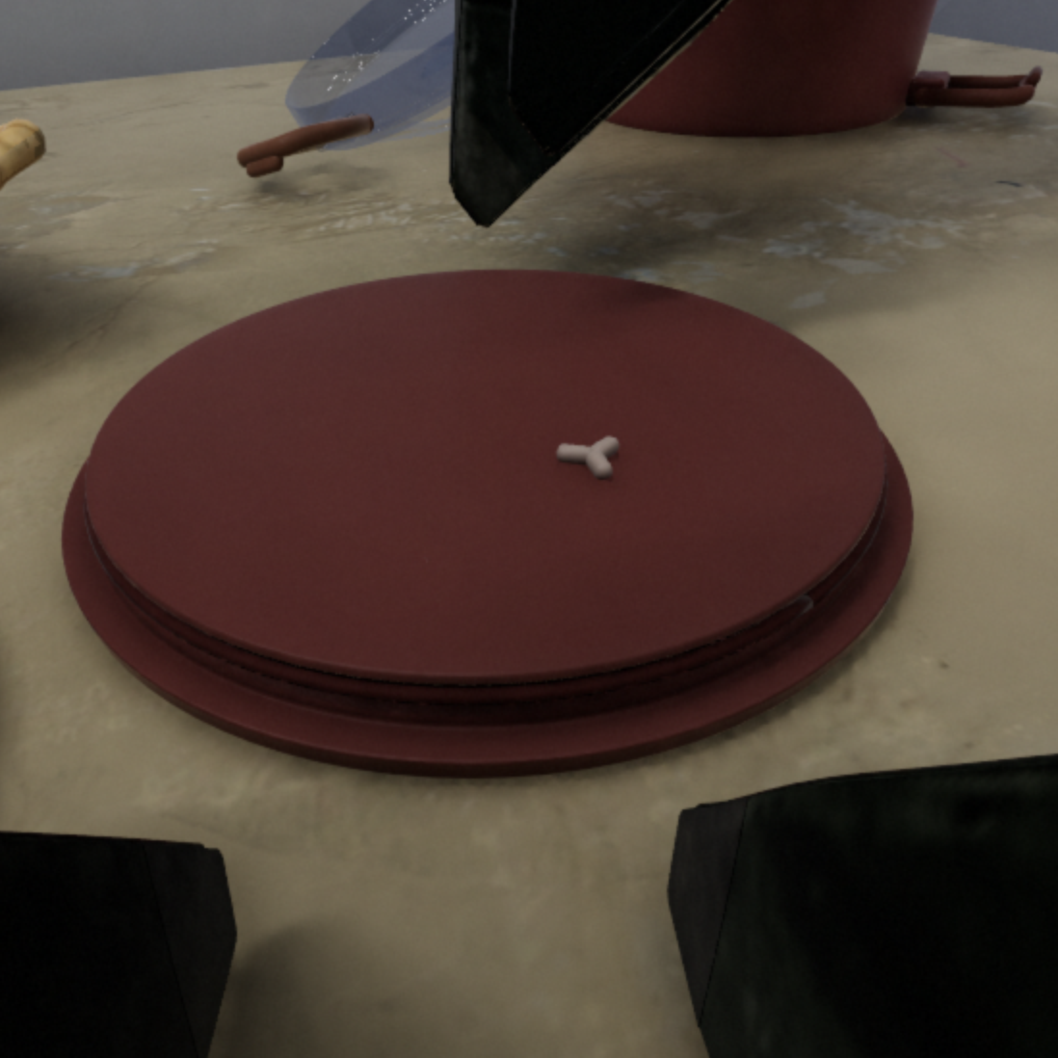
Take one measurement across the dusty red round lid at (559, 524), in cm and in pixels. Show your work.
True span ≈ 13.0 cm
Edges: (61, 524), (912, 524)
Span in pixels = 912 − 61 = 851 px
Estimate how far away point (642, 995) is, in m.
0.079
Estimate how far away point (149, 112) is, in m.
0.404
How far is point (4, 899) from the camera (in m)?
0.042
